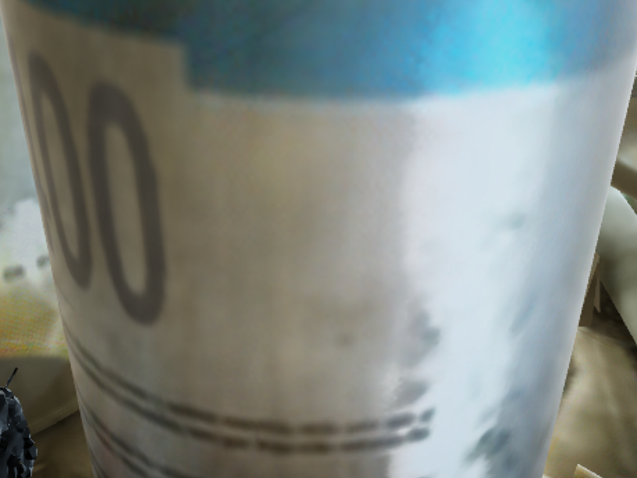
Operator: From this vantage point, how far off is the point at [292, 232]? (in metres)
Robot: Approx. 0.065 m
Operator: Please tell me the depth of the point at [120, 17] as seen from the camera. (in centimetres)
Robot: Approx. 5.9 cm
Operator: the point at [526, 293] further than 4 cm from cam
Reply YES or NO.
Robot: YES
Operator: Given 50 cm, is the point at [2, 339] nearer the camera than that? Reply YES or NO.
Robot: YES
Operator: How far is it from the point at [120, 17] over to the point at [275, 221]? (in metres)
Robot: Approx. 0.019 m
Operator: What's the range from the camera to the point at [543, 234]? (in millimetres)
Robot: Approx. 73 mm
